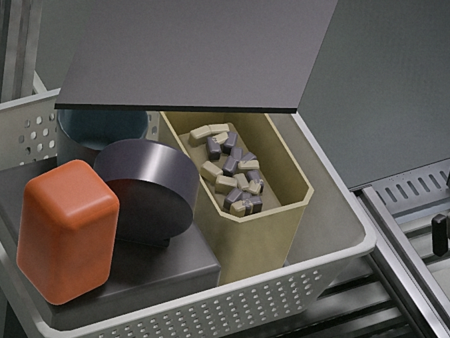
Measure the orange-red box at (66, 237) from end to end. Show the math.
Real span ≈ 11.6 cm
Endpoints: (59, 304), (75, 160)
Apparent span = √((75 - 59)² + (304 - 160)²) = 145 px
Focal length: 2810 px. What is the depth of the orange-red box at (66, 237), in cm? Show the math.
Distance from the camera = focal length × real span / apparent span = 2810 × 11.6 / 145 = 224.8 cm
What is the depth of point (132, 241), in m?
2.267
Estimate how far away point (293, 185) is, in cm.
231.9
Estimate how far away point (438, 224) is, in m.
2.265
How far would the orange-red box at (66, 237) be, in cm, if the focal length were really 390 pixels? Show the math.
Distance from the camera = focal length × real span / apparent span = 390 × 11.6 / 145 = 31.2 cm
